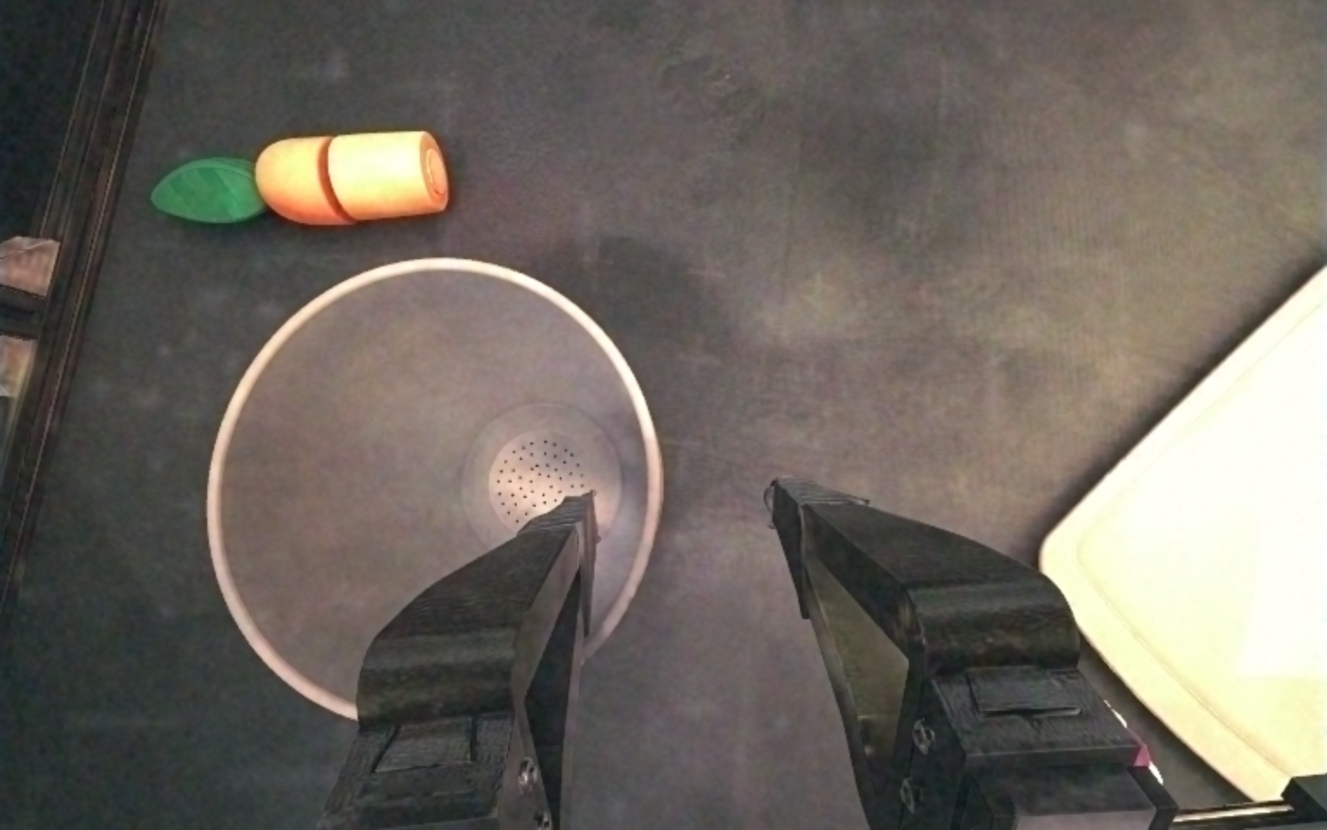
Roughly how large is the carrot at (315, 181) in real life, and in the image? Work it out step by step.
True size ~ 13.4 cm
Opposite edges: (152, 193), (445, 172)
Apparent size = sqrt((445 - 152)**2 + (193 - 172)**2) = 294 px
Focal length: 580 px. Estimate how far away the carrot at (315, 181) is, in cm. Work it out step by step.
Distance = focal length * true size / apparent size = 580 * 13.4 / 294 = 26.4 cm
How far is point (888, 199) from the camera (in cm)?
26.6
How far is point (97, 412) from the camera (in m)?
0.285
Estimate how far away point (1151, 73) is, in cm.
26.3
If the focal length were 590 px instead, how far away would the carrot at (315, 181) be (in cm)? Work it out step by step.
Distance = focal length * true size / apparent size = 590 * 13.4 / 294 = 26.9 cm
